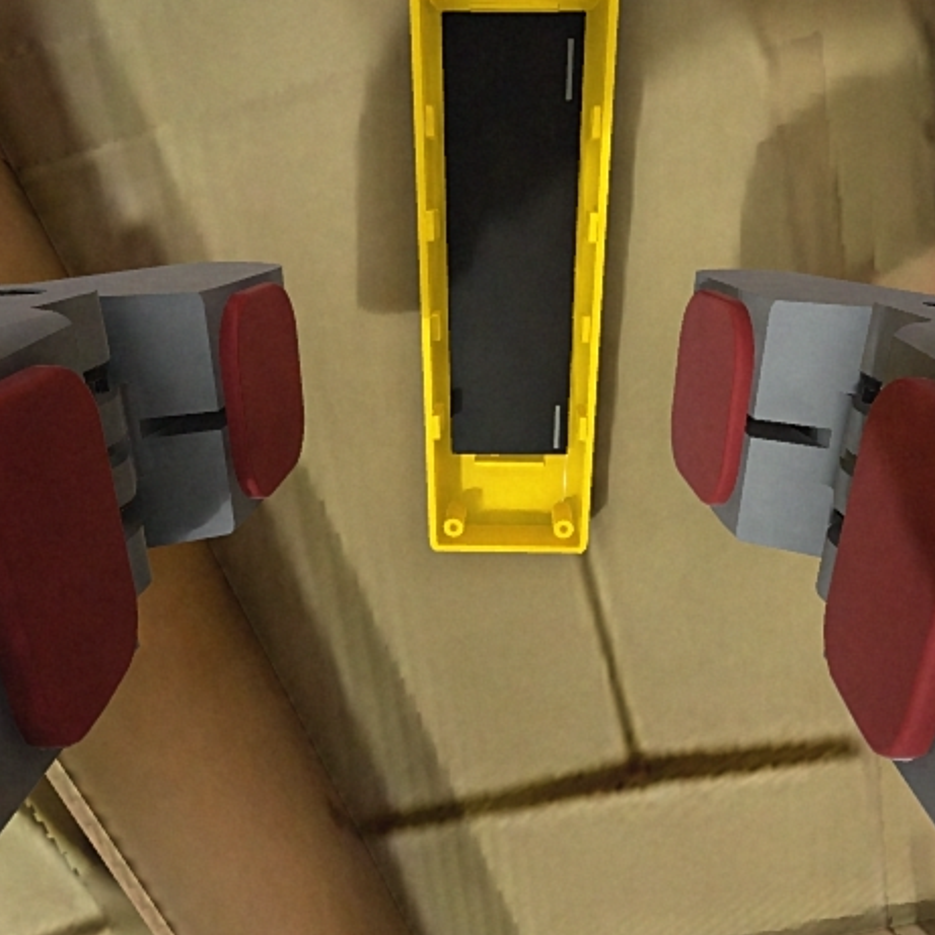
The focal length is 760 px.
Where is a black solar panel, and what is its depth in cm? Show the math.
Position in the image: (520, 305)
Endpoints: (446, 232), (575, 232)
Size in pixels = 575 - 446 = 129 px
True size ≈ 2.9 cm
Distance from the camera = focal length * true size / size in pixels = 760 * 2.9 / 129 = 17.1 cm
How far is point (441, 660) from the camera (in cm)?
22.4
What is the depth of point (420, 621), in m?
0.22
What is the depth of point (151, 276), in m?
0.11
